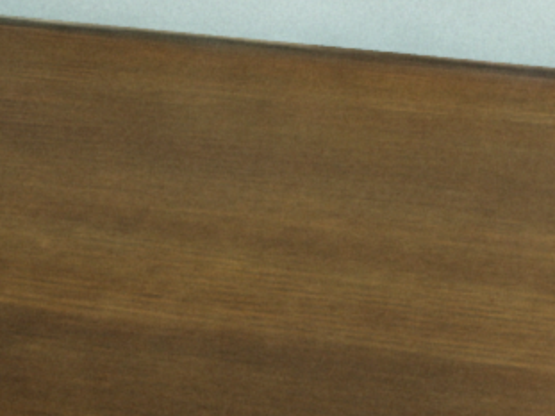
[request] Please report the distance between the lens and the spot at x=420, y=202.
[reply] It's roughly 32.1 inches from the lens.
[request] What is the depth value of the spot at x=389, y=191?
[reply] Depth: 32.4 inches.
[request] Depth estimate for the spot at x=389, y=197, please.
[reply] The depth is 32.3 inches.
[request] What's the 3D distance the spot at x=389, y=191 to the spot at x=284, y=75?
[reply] Looks like 2.9 inches.
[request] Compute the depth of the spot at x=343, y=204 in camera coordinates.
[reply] 32.2 inches or so.
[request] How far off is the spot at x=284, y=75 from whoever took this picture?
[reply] About 34.6 inches from the camera.
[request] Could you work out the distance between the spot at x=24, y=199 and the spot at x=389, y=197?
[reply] Approximately 4.1 inches.
